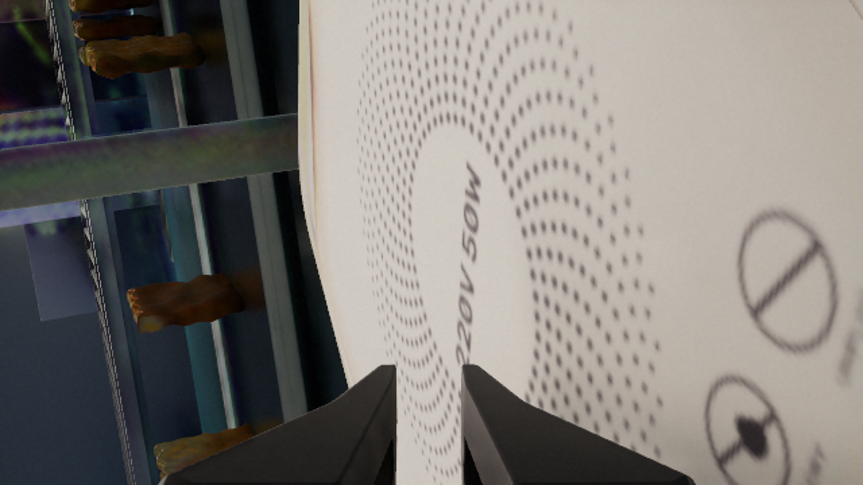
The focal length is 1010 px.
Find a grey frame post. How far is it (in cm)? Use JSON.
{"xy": [70, 160], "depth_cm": 39.3}
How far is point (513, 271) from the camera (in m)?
0.19
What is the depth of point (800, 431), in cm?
12.1
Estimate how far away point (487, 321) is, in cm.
20.6
